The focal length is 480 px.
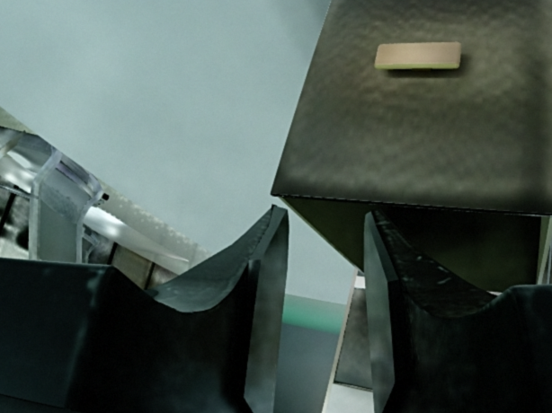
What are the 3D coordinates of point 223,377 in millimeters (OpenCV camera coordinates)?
(-9, 28, 76)

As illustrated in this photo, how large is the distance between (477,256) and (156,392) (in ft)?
0.896

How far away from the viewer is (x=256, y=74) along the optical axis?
36.6cm

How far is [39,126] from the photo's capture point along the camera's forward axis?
24.99 inches

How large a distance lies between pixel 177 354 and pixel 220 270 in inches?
1.62

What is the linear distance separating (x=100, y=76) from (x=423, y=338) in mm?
447

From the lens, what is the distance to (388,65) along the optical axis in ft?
0.585

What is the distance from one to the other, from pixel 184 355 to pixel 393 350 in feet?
0.137

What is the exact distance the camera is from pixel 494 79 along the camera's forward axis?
0.165 m

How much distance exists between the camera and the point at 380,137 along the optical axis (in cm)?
17.8

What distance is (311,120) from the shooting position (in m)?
0.196

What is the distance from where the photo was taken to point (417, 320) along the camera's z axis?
7.1 centimetres

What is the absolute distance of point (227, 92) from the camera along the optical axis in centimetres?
40.5

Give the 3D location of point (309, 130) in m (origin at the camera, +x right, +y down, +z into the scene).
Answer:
(0.014, -0.031, 0.194)

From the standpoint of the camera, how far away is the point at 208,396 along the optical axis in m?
0.066

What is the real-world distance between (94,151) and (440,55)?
59.6 centimetres

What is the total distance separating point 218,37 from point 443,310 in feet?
1.009

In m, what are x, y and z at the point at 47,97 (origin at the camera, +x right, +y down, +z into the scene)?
(-0.280, -0.126, 0.527)
